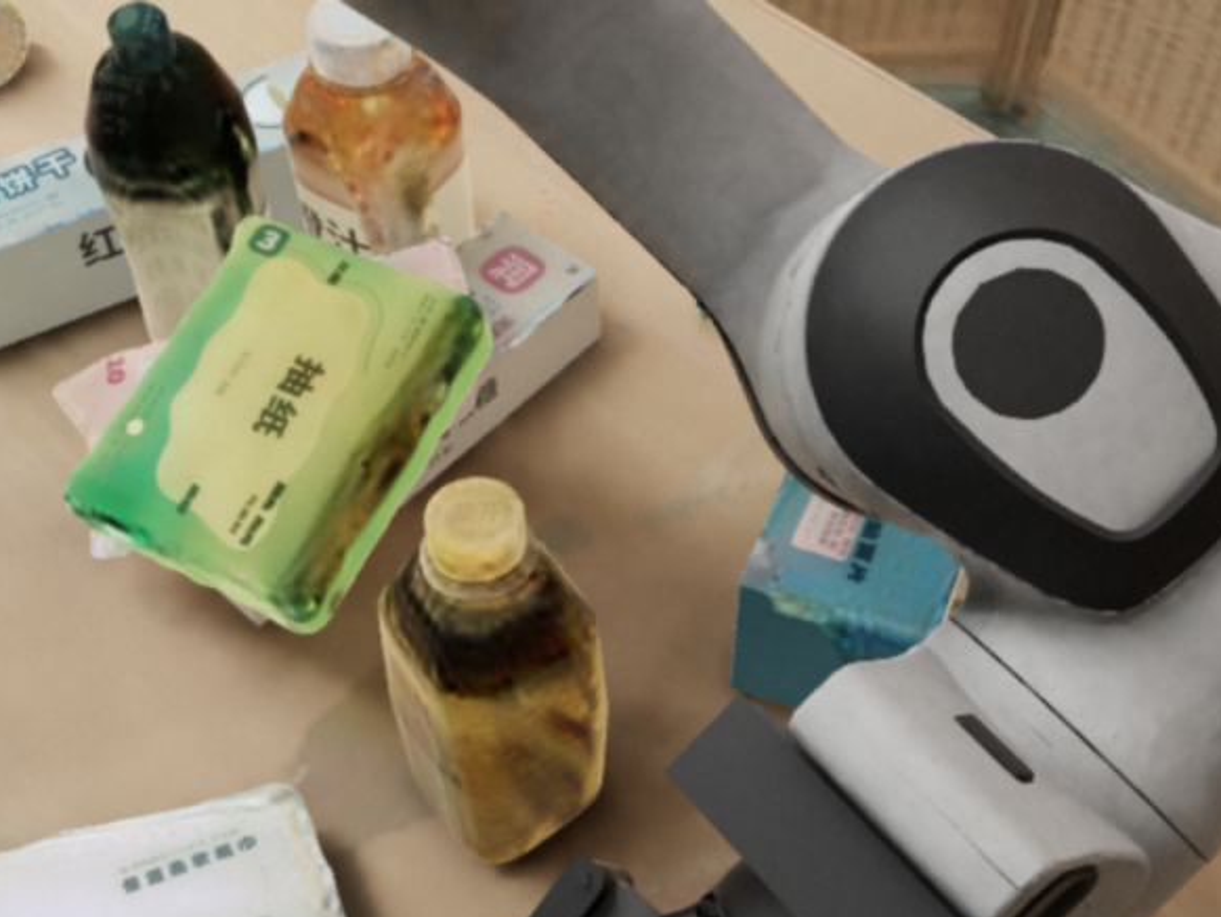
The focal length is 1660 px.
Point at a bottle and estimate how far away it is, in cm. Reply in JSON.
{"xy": [458, 659], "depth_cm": 50.5}
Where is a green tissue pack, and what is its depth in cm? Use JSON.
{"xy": [280, 527], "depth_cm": 58.9}
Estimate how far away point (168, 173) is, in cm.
64.7
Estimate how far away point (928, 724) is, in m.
0.36
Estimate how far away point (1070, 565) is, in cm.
36.9
